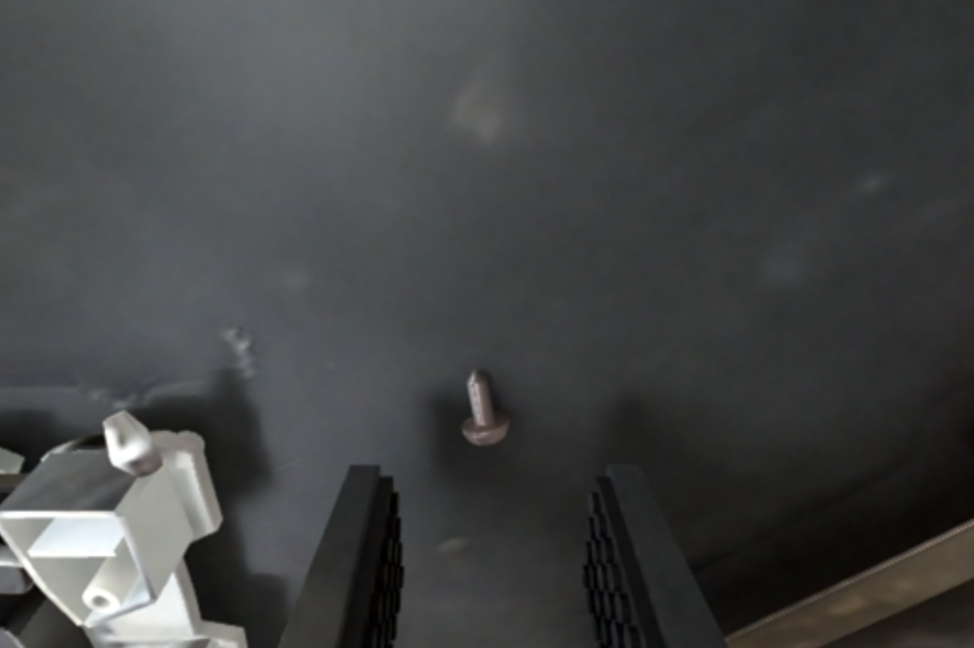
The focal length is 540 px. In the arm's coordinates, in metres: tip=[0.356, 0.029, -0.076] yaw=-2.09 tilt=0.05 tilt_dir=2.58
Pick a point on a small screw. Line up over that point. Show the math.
Small screw: pixel (486, 429)
Spot straight below the gripper: (490, 439)
Offset right in the picture ~ -0.001 m
Offset up in the picture ~ 0.002 m
Picture right, in the arm's axes = (cos(yaw), sin(yaw)) = (cos(-2.09), sin(-2.09)) = (-0.496, -0.868)
Picture up, in the arm's axes = (-sin(yaw), cos(yaw)) = (0.868, -0.496)
Move = offset right * picture right + offset up * picture up = -0.001 * (-0.496, -0.868) + 0.002 * (0.868, -0.496) = (0.002, 0.000) m
Goal = tip + move = (0.356, 0.029) + (0.002, 0.000) = (0.358, 0.029) m
Length of the move = sqrt(0.002**2 + 0.000**2) = 0.002 m
Already lined up (within 0.02 m)? 0.002 < 0.02, so yes
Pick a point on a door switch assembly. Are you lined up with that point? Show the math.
Door switch assembly: pixel (64, 617)
Spot straight below the gripper: (490, 439)
Offset right in the picture ~ -0.083 m
Offset up in the picture ~ -0.036 m
Picture right, in the arm's axes = (cos(yaw), sin(yaw)) = (cos(-2.09), sin(-2.09)) = (-0.496, -0.868)
Picture up, in the arm's axes = (-sin(yaw), cos(yaw)) = (0.868, -0.496)
Move = offset right * picture right + offset up * picture up = -0.083 * (-0.496, -0.868) + (-0.036) * (0.868, -0.496) = (0.010, 0.090) m
Goal = tip + move = (0.356, 0.029) + (0.010, 0.090) = (0.366, 0.119) m
Length of the move = sqrt(0.010**2 + 0.090**2) = 0.091 m
Lined up (within 0.02 m)? 0.091 >= 0.02, so no
